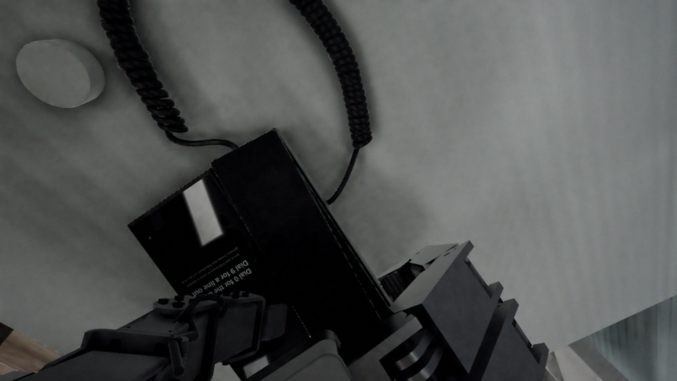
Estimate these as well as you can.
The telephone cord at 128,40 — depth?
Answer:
16.9 cm
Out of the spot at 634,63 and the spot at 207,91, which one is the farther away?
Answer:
the spot at 634,63
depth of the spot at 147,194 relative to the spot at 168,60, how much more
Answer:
3.8 cm
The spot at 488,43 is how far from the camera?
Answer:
21.9 cm
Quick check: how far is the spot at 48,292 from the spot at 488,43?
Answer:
39.1 cm
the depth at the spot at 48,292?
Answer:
25.8 cm
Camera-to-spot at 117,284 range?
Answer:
26.5 cm
